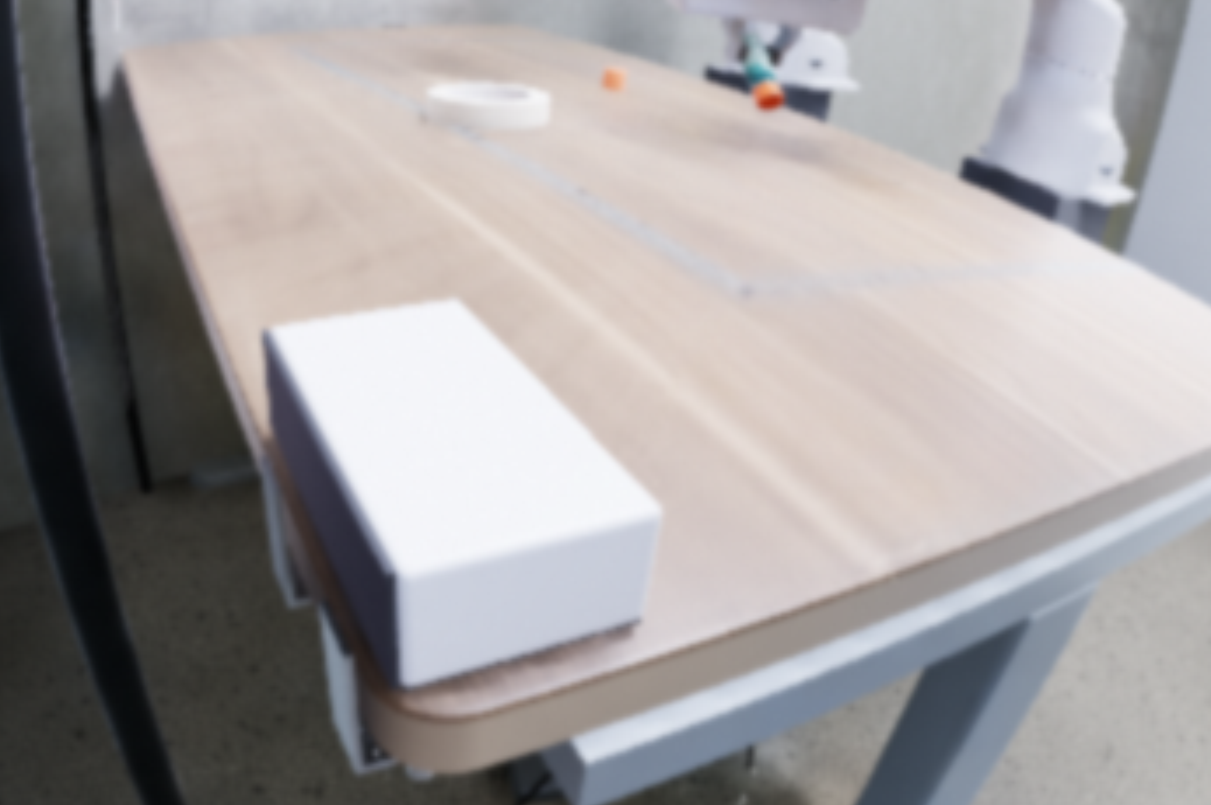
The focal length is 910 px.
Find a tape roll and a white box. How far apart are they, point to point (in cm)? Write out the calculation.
Tape roll: pixel (442, 103), depth ≈ 74.8 cm
White box: pixel (425, 439), depth ≈ 24.8 cm
Offset across the image ≈ 35.3 cm
Depth offset = 74.8 − 24.8 = 50.0 cm
Total distance = √(offset across the image² + depth offset²) = √(35.3² + 50.0²) = 61.2 cm
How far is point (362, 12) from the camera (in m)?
1.398
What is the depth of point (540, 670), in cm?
24.1
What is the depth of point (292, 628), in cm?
144.7
